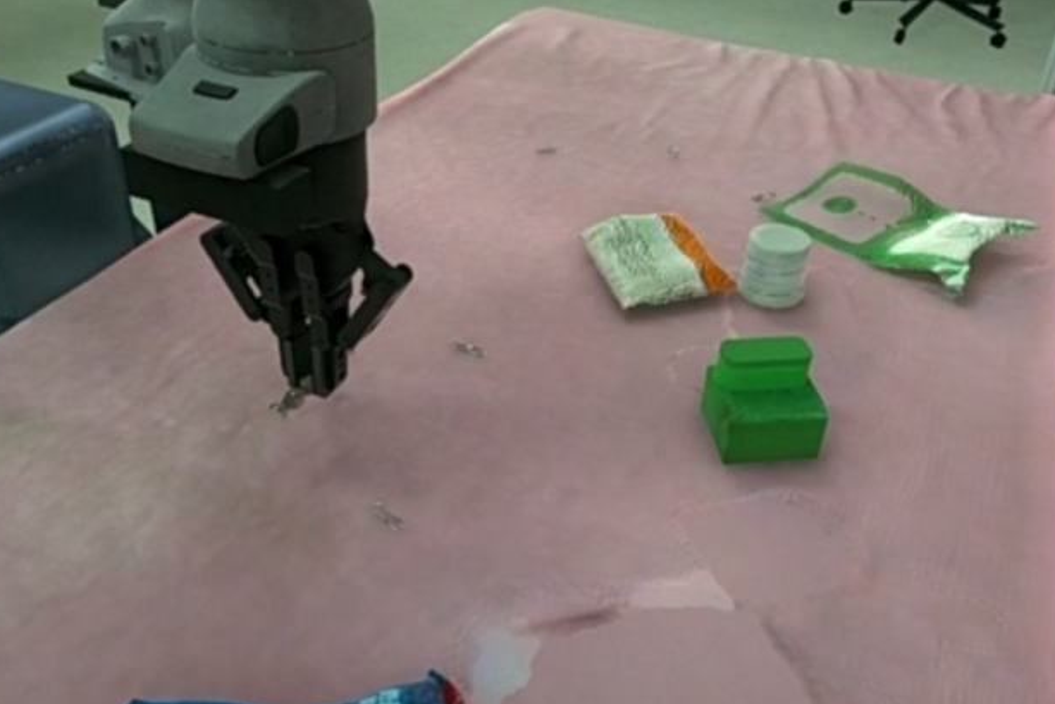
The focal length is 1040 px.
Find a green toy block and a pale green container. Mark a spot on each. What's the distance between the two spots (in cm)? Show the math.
Green toy block: at (780, 401), depth ≈ 67.0 cm
Pale green container: at (758, 279), depth ≈ 82.9 cm
Difference in the image plane ≈ 9.6 cm
Depth difference = 82.9 - 67.0 = 15.9 cm
Distance = √(difference in the image plane² + depth difference²) = √(9.6² + 15.9²) = 18.6 cm
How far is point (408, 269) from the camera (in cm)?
58.0
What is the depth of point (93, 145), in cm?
103.6
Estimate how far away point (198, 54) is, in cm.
50.0
